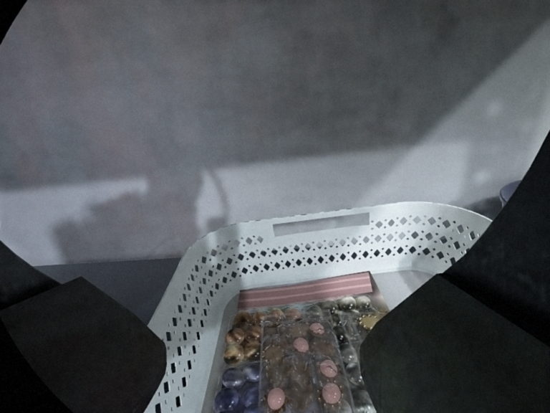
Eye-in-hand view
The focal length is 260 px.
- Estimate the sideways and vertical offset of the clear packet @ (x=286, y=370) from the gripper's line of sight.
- right: 0.5 in; down: 2.4 in
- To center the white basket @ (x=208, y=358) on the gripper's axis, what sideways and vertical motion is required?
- left: 1.9 in; down: 3.1 in
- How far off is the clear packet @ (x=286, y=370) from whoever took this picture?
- 6.6 in
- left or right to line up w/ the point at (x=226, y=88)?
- left
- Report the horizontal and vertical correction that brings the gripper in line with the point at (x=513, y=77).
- right: 9.3 in; up: 6.5 in
